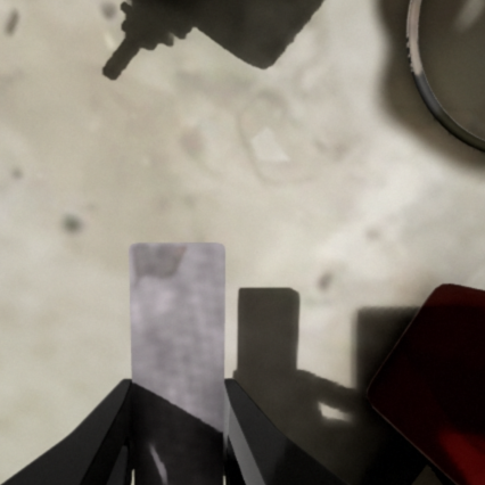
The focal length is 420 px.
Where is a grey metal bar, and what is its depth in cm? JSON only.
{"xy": [180, 432], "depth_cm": 11.1}
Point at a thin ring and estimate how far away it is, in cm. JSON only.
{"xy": [418, 70], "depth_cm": 17.5}
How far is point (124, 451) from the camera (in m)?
0.102
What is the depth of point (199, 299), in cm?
10.6
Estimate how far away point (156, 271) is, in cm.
10.5
